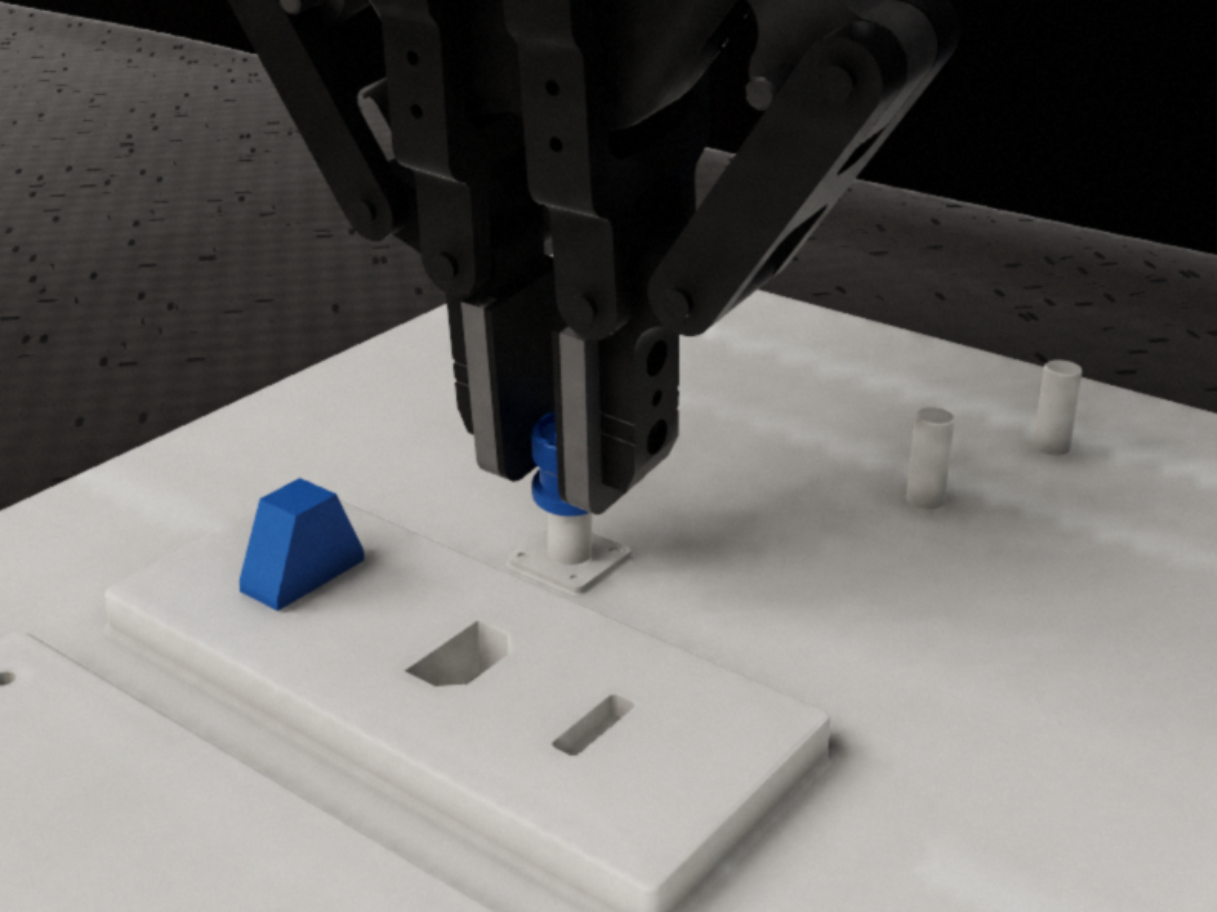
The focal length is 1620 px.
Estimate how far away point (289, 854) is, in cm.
22.3
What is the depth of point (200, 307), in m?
0.440
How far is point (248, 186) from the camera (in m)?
0.532
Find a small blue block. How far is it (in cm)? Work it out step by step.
Position in the image: (289, 541)
Edge pixels: (241, 570), (344, 511)
Apparent size = sqrt((344 - 241)^2 + (570 - 511)^2) = 119 px
Physical size ≈ 2.0 cm
Depth = focal length * physical size / apparent size = 1620 * 2.0 / 119 = 27.2 cm
